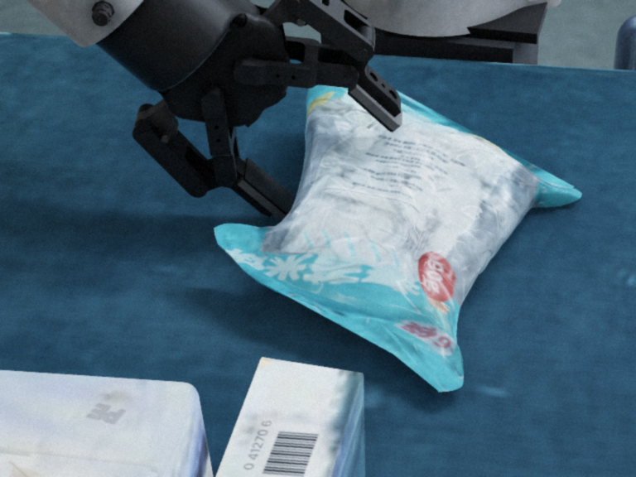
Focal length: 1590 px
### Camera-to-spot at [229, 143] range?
90.9 cm

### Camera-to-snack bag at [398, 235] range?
87.2 cm

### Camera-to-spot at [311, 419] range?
71.8 cm

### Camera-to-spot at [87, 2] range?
82.6 cm

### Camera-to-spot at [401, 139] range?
93.1 cm

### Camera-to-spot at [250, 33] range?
87.1 cm

